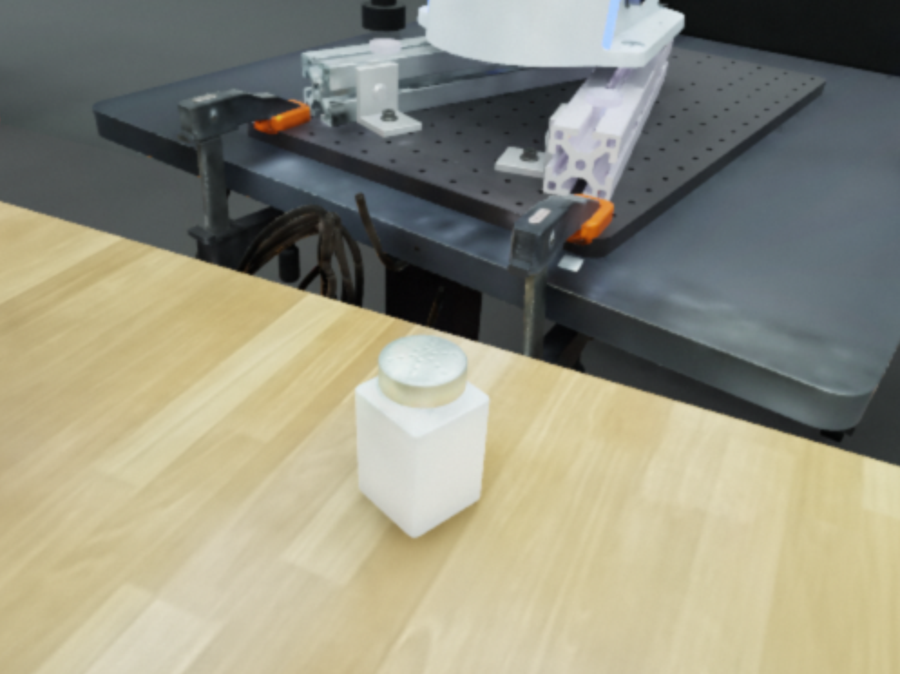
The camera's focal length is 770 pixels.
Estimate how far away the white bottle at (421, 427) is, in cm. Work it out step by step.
Real size ≈ 7.3 cm
Endpoints: (421, 335), (421, 534)
Apparent size = 534 − 335 = 199 px
Distance from the camera = focal length × real size / apparent size = 770 × 7.3 / 199 = 28.2 cm
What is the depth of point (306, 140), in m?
0.55
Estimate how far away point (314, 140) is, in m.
0.55
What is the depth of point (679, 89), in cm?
68.2
